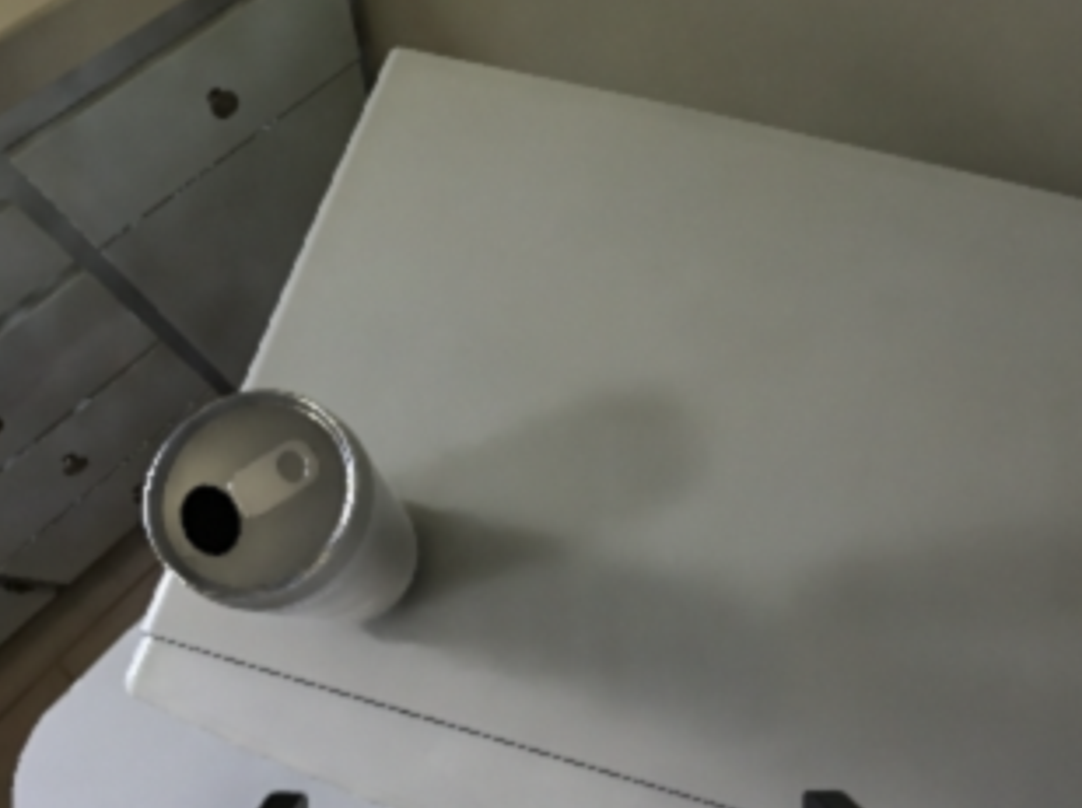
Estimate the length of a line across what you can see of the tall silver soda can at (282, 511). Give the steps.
Real span ≈ 5.7 cm
Endpoints: (269, 614), (298, 395)
Span in pixels = sqrt((298 - 269)^2 + (614 - 395)^2) = 221 px
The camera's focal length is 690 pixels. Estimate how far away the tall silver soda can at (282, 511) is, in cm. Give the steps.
Depth = focal length * real span / span in pixels = 690 * 5.7 / 221 = 17.8 cm
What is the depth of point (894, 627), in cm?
30.4
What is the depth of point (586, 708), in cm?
29.1
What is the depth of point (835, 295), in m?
0.365
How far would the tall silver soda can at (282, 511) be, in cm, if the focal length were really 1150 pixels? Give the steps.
Depth = focal length * real span / span in pixels = 1150 * 5.7 / 221 = 29.7 cm
